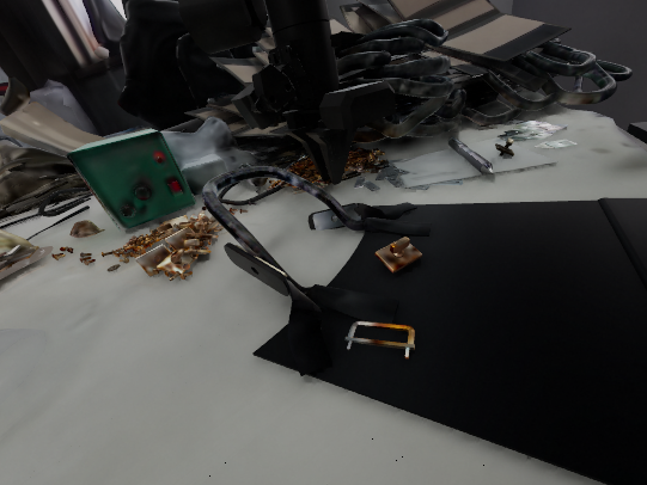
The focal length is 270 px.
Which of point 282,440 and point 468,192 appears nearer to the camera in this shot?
point 282,440

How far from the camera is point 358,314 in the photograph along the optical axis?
0.476 ft

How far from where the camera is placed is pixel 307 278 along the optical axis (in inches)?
7.53

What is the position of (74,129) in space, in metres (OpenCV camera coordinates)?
(-0.693, -0.315, 0.801)

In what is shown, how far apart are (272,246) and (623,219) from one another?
0.829 ft

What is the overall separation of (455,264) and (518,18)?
25.35 inches

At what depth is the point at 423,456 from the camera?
0.090 metres

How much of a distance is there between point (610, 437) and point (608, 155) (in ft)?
0.979

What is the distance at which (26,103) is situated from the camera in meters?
0.742

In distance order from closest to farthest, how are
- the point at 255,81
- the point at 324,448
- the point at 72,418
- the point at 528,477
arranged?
the point at 528,477 → the point at 324,448 → the point at 72,418 → the point at 255,81

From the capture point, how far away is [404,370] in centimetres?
11.5

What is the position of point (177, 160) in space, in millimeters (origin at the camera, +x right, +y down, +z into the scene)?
(-234, -132, 453)

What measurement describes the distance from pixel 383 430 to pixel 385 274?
0.299ft

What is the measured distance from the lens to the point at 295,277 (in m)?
0.196

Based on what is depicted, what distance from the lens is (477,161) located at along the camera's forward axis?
0.914ft

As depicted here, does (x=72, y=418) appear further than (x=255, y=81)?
No

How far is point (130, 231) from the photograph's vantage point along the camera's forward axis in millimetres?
357
